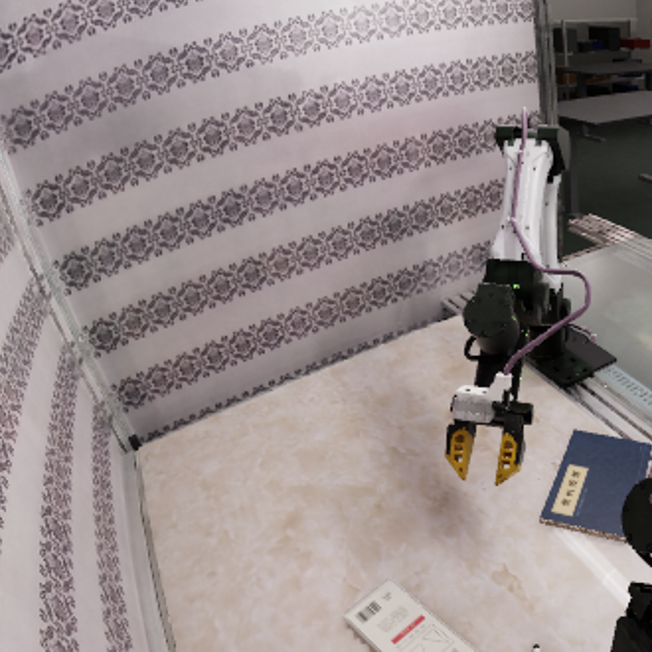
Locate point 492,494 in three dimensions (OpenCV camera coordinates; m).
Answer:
(0.228, 0.233, 0.743)

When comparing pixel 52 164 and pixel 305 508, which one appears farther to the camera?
pixel 52 164

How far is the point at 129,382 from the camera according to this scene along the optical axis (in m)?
1.071

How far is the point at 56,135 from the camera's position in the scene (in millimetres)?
846

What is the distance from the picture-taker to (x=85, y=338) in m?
1.006

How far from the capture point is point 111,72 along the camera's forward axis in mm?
836

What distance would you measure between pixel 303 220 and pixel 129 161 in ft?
1.111

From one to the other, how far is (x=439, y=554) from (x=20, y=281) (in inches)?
29.34

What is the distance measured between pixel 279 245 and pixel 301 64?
1.099ft

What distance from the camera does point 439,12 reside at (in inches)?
37.87

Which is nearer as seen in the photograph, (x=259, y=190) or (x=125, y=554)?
(x=125, y=554)

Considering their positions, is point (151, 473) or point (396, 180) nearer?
point (151, 473)

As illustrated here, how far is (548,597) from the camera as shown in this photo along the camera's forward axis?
0.582 metres

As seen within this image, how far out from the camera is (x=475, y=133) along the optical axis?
43.20 inches

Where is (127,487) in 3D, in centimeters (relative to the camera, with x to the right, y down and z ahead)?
(-36.9, 27.9, 97.8)

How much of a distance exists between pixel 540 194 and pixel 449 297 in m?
0.535

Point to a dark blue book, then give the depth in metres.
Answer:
[597, 508], 0.658 metres

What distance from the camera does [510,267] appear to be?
0.698m

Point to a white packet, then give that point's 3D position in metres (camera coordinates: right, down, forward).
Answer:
[415, 647], at (0.090, 0.359, 0.568)
